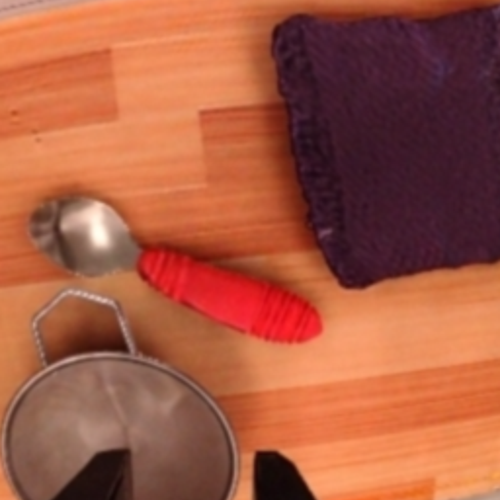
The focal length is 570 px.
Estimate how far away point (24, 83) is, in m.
0.203
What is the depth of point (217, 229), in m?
0.224
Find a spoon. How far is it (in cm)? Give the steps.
Pixel: (219, 297)
Edge pixels: (33, 212), (308, 341)
Size in the image = √((308 - 33)² + (341 - 212)²) = 304 px
True size ≈ 12.2 cm
Distance = focal length × true size / size in the image = 570 × 12.2 / 304 = 22.9 cm
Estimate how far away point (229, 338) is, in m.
0.238
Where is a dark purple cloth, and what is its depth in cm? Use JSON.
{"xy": [428, 131], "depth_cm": 20.2}
